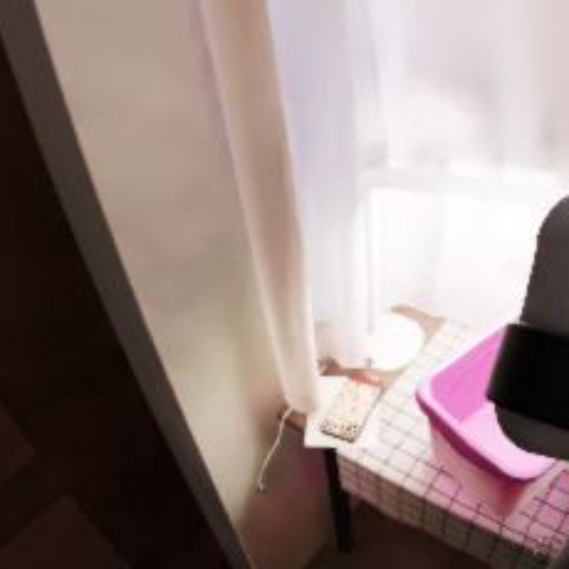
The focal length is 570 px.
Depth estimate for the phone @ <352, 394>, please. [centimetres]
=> 110.4cm
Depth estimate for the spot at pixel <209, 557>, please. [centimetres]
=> 136.1cm
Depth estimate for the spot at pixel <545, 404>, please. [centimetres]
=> 35.2cm
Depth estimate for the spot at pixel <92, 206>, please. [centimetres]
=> 67.3cm
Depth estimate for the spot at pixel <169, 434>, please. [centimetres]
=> 103.6cm
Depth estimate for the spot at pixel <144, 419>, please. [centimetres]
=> 101.3cm
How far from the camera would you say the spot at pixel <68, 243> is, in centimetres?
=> 77.1cm
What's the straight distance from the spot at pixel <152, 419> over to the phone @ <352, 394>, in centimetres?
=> 38.9cm
